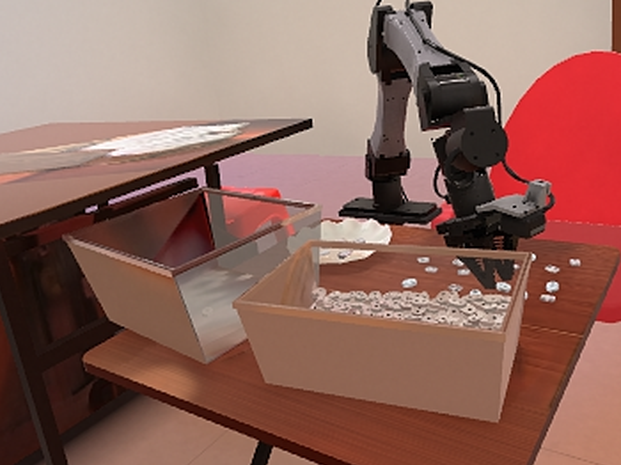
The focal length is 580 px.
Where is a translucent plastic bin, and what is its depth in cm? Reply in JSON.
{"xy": [476, 371], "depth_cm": 54.2}
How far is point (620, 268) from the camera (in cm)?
113.2
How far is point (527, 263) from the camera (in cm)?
63.9
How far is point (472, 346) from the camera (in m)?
0.530
